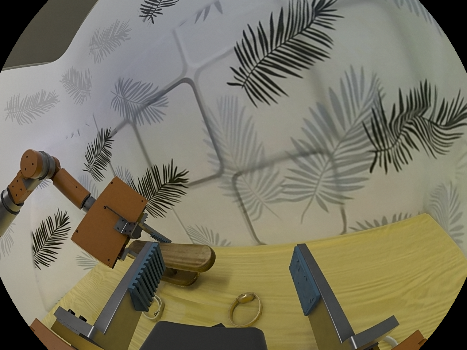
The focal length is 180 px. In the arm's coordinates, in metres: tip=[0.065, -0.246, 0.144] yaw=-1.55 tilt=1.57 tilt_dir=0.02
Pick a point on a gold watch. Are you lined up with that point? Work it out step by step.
Gold watch: at (247, 295)
Where the gripper would land if lowered straight down: (275, 341)
Gap right in the image ≈ -0.029 m
Gap up in the image ≈ 0.085 m
Image right, in the arm's axes = (cos(yaw), sin(yaw)) = (cos(-1.55), sin(-1.55)) = (0.021, -1.000)
Image up, in the arm's axes = (-sin(yaw), cos(yaw)) = (1.000, 0.021)
Move = gap right × image right + gap up × image up = -0.029 × (0.021, -1.000) + 0.085 × (1.000, 0.021) = (0.084, 0.031) m
Goal = tip + move = (0.065, -0.246) + (0.084, 0.031) = (0.149, -0.215) m
Length of the move = √(0.084² + 0.031²) = 0.090 m
Lined up (within 0.02 m)? 0.090 ≥ 0.02, so no
